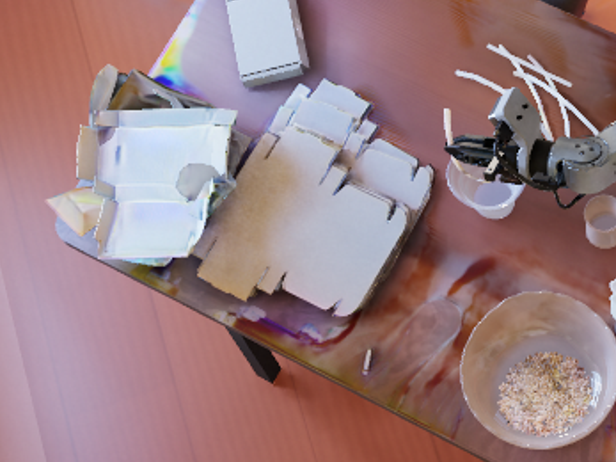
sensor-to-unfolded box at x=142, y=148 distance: 2.56 metres.
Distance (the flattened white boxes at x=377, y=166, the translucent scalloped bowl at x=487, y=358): 0.30 metres.
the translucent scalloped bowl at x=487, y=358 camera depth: 2.41 metres.
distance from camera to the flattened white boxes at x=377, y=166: 2.54 metres.
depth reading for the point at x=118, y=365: 3.28 metres.
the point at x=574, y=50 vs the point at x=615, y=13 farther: The point at x=615, y=13.
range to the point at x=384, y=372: 2.45 metres.
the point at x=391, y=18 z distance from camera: 2.63 metres.
